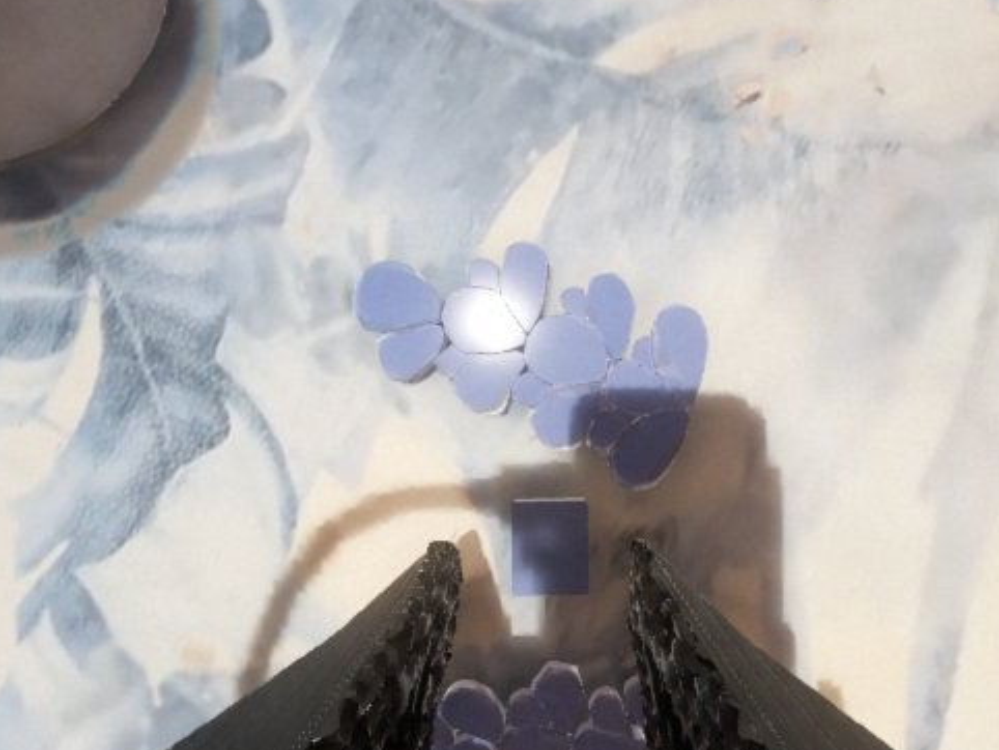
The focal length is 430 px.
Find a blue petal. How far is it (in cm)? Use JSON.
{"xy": [664, 438], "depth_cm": 10.2}
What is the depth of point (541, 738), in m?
0.100
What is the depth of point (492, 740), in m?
0.100
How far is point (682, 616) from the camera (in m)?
0.064
